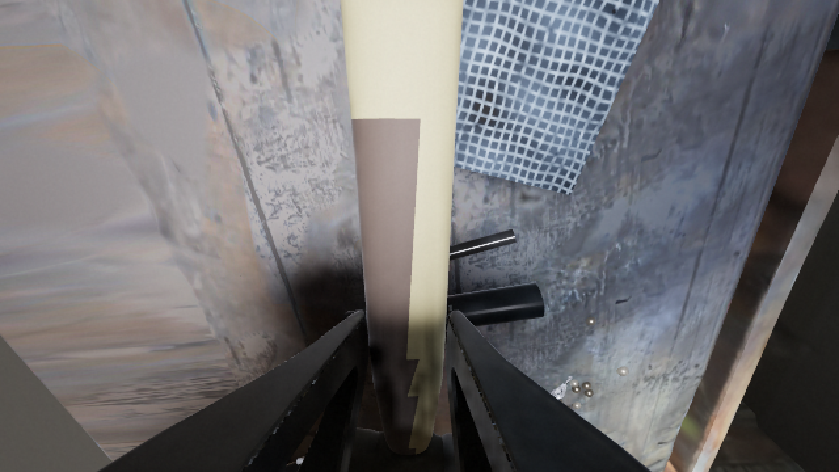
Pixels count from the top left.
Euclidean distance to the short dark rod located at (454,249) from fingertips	70 millimetres
